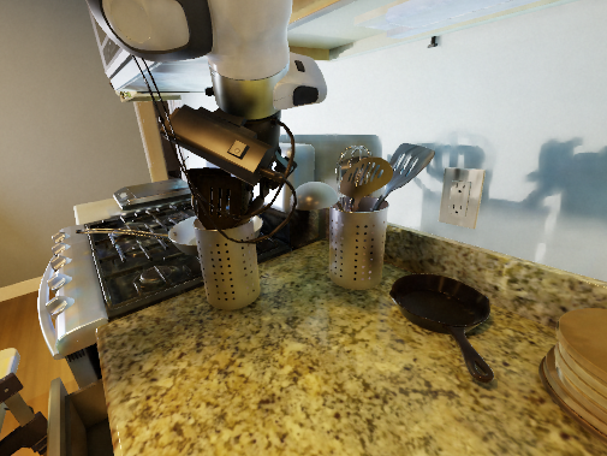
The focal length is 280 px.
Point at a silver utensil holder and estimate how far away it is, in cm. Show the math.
Pixel: (367, 282)
Endpoints: (329, 243), (384, 243)
Apparent size = 384 - 329 = 55 px
True size: about 11.2 cm
Depth = focal length * true size / apparent size = 280 * 11.2 / 55 = 57.0 cm
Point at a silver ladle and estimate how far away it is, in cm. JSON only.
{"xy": [316, 196], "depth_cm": 49.1}
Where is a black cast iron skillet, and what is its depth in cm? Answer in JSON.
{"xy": [458, 314], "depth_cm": 51.2}
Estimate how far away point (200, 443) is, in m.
0.34
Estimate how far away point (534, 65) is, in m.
0.42
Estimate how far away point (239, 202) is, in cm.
47.5
